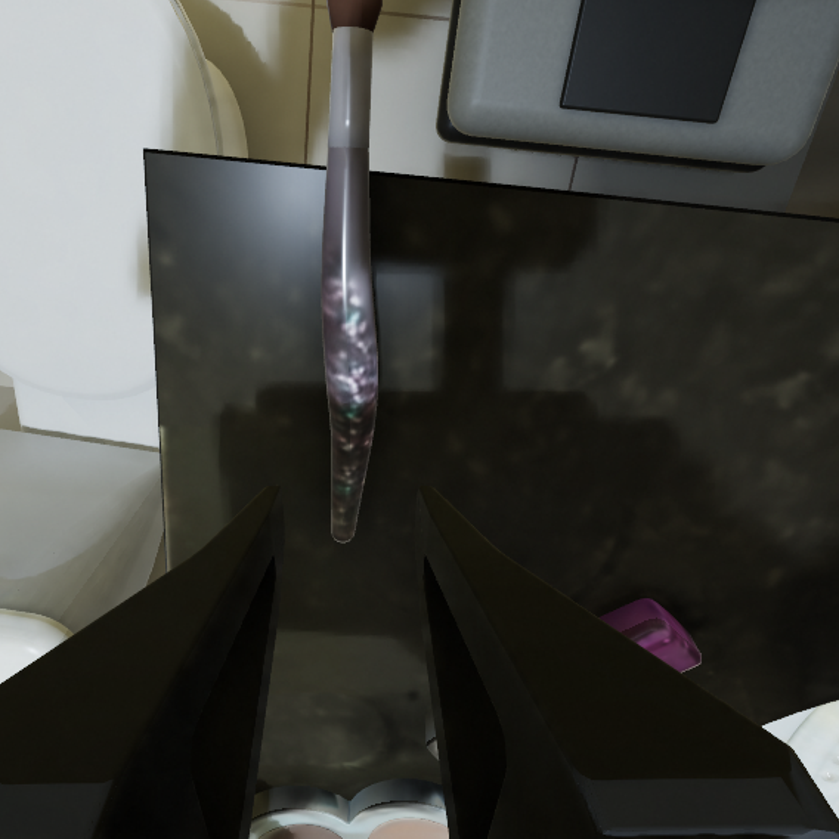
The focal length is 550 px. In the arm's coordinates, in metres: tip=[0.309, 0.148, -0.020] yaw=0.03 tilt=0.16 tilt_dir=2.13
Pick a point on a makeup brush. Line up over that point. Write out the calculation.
Makeup brush: at (346, 226)
Going straight down, the gripper lands at: (354, 475)
Offset right in the image ≈ -0.001 m
Offset up in the image ≈ 0.056 m
Image right, in the arm's axes = (cos(yaw), sin(yaw)) = (cos(0.03), sin(0.03)) = (1.000, 0.030)
Image up, in the arm's axes = (-sin(yaw), cos(yaw)) = (-0.030, 1.000)
Move = offset right × image right + offset up × image up = -0.001 × (1.000, 0.030) + 0.056 × (-0.030, 1.000) = (-0.003, 0.056) m
New position = tip + move = (0.309, 0.148) + (-0.003, 0.056) = (0.306, 0.204) m
Length of the move = √((-0.003)² + 0.056²) = 0.056 m
Lined up before the move (within 0.02 m)? 0.056 ≥ 0.02, so no
